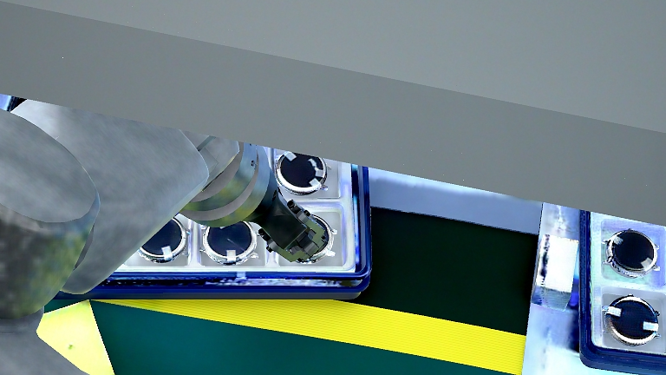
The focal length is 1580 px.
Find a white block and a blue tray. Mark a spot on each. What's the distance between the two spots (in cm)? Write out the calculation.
White block: at (558, 286), depth ≈ 135.0 cm
Blue tray: at (166, 292), depth ≈ 132.7 cm
Offset in the image plane ≈ 33.3 cm
Depth offset = 135.0 - 132.7 = 2.3 cm
Total distance = sqrt(offset in the image plane^2 + depth offset^2) = sqrt(33.3^2 + 2.3^2) = 33.4 cm
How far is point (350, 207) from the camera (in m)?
1.341
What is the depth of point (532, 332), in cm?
135.3
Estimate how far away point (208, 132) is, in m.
0.567
